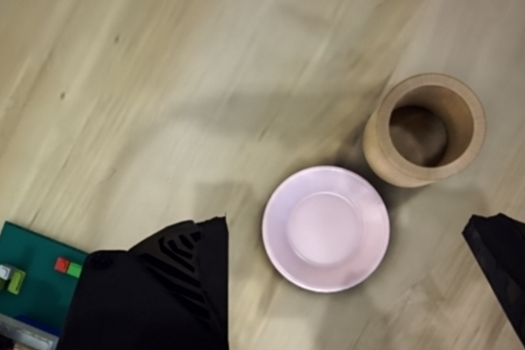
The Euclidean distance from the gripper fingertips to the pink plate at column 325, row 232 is 13 cm.
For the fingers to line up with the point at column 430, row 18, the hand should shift 9 cm to the right.
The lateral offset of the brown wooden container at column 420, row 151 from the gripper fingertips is 7 cm to the right.
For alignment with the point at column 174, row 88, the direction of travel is left.
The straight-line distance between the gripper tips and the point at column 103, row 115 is 22 cm.
